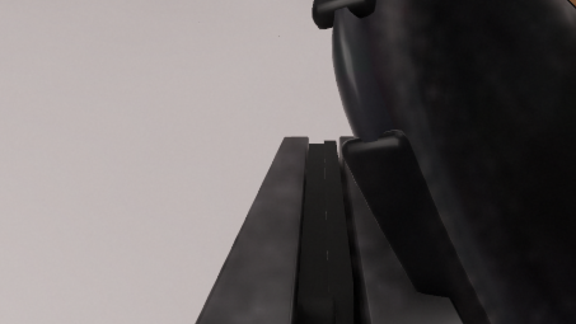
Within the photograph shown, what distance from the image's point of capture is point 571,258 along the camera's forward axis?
0.10 meters

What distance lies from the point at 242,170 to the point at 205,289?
3.78 inches

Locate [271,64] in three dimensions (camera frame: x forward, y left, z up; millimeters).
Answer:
(434, 15, 96)

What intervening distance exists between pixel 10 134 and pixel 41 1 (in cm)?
24.9

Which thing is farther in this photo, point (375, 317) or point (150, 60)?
point (150, 60)

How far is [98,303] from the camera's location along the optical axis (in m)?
0.27

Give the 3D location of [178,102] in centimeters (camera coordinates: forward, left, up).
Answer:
(39.7, 9.4, 5.3)

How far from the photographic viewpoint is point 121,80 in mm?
424

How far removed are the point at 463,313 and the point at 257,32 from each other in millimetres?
471

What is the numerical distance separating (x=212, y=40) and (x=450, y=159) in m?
0.42

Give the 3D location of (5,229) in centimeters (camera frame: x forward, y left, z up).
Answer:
(30.9, 18.4, -4.4)

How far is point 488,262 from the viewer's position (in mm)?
71

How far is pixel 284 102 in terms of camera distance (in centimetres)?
39.1

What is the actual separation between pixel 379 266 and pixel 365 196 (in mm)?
11

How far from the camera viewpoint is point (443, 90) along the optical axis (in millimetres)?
114

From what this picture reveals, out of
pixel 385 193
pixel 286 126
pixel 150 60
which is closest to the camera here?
pixel 385 193

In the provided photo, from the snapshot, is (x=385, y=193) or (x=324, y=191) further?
(x=324, y=191)

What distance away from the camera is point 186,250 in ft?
0.95

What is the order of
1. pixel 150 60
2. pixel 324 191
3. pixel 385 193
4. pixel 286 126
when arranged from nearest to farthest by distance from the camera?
pixel 385 193, pixel 324 191, pixel 286 126, pixel 150 60

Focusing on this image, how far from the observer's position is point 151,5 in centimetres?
53.1

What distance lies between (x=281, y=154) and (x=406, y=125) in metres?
0.04

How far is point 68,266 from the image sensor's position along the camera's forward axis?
0.938 feet
